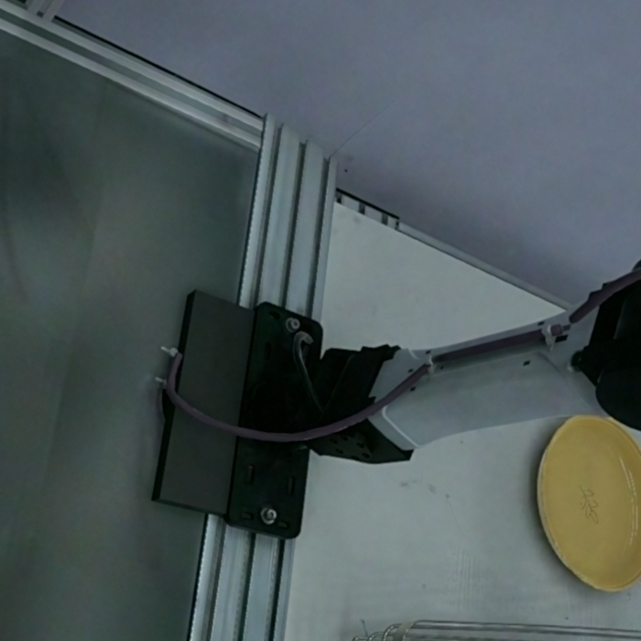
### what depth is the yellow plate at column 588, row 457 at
107.1 cm

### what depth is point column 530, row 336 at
59.9 cm

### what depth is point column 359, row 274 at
95.8 cm

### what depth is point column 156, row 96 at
86.9 cm

